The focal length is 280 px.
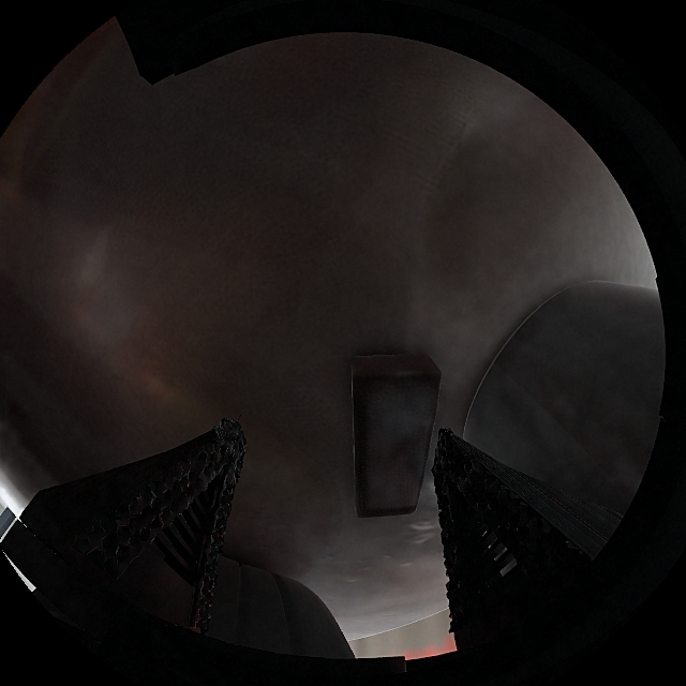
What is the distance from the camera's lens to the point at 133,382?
0.20 metres

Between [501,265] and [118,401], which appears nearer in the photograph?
[501,265]

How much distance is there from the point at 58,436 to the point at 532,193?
627mm

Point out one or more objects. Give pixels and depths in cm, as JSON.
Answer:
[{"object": "dark rectangular block", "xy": [390, 386], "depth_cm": 16.1}]

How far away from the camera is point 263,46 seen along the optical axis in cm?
10.3

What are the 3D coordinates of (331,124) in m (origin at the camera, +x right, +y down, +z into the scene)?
(-0.007, -0.132, 0.130)

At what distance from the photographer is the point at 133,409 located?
20.8cm

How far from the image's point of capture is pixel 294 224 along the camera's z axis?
154mm

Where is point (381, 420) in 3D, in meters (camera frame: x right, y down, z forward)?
(0.024, 0.050, 0.170)

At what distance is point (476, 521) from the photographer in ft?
0.22

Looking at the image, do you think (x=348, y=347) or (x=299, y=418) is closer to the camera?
(x=348, y=347)

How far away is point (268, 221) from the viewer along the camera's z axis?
153mm

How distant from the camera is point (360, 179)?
0.471ft

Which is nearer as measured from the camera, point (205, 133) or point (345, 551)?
point (205, 133)

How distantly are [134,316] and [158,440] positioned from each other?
5.03 inches

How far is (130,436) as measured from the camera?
0.727 ft

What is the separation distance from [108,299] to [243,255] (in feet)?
0.44

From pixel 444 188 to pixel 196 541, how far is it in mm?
208
